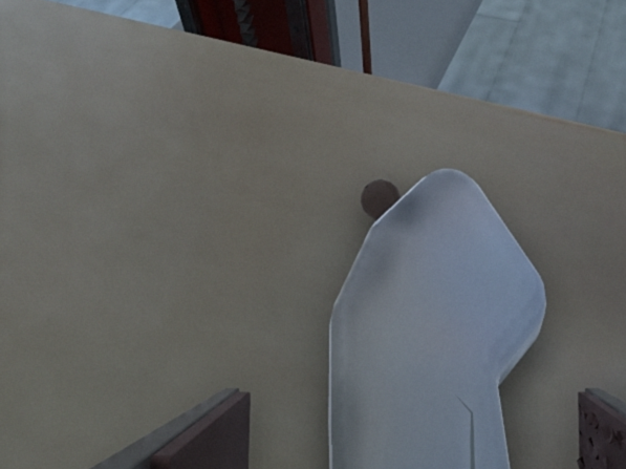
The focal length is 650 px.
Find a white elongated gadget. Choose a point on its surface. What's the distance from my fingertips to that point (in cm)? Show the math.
Where the fingertips would meet: pixel (412, 433), depth ≈ 15.3 cm
White elongated gadget: pixel (434, 367), depth ≈ 15.8 cm
Ahead = object depth - fingertip depth = 15.8 - 15.3 = 0.5 cm
Right of the fingertips ≈ 0.6 cm
Down from the fingertips ≈ -1.4 cm
Straight-line distance = √(ahead² + right² + down²) = √(0.5² + 0.6² + (-1.4)²) = 1.6 cm
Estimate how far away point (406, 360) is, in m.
0.159
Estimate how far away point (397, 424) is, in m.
0.150
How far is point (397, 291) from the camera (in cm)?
17.1
